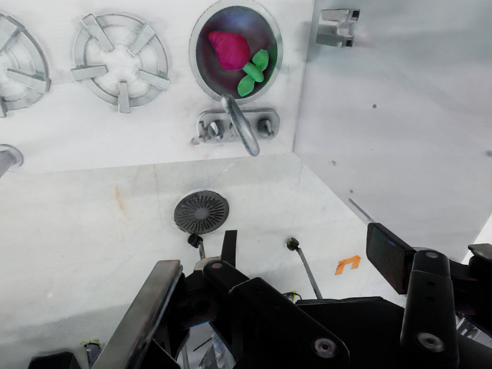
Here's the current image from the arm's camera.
Q1. Break down the path from the hand to the toy tap knob located at [215, 132] into its three gripper-frame parts. Answer in cm. Tell me briefly.
A1. About 8.4 centimeters left, 4.5 centimeters up and 32.0 centimeters forward.

Q2. Break down the path from the hand to the spot at pixel [234, 92] into its three gripper-frame parts. Answer in cm. Tell me briefly.
A2. About 5.3 centimeters left, 11.4 centimeters up and 38.5 centimeters forward.

Q3. Break down the path from the hand to the spot at pixel [304, 91] into its three gripper-frame parts. Answer in cm. Tell me briefly.
A3. About 7.8 centimeters right, 11.7 centimeters up and 39.4 centimeters forward.

Q4. Break down the path from the hand to the spot at pixel [90, 84] into its three gripper-frame parts. Answer in cm. Tell me briefly.
A4. About 27.0 centimeters left, 11.8 centimeters up and 29.0 centimeters forward.

